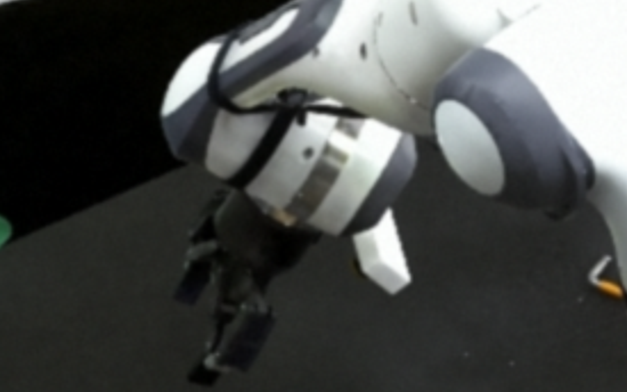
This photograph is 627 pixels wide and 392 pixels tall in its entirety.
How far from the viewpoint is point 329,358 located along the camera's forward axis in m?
3.35

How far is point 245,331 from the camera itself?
10.021 ft

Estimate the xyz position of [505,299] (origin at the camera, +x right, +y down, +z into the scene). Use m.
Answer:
(0.162, 0.088, 3.382)

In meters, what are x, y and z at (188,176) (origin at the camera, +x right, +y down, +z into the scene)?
(-0.111, -0.017, 3.528)

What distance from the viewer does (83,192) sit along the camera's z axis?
4257 millimetres

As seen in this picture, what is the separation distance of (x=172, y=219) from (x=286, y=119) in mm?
625

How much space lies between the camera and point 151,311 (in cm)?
341.4

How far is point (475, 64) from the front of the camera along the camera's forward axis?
8.284ft

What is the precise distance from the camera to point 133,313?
11.201ft

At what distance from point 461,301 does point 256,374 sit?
187 millimetres

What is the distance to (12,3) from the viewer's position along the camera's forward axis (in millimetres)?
4063

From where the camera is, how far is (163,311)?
3.41 metres

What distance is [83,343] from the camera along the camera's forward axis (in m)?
3.40

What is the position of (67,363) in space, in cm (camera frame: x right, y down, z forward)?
(-20.8, 14.2, 338.0)
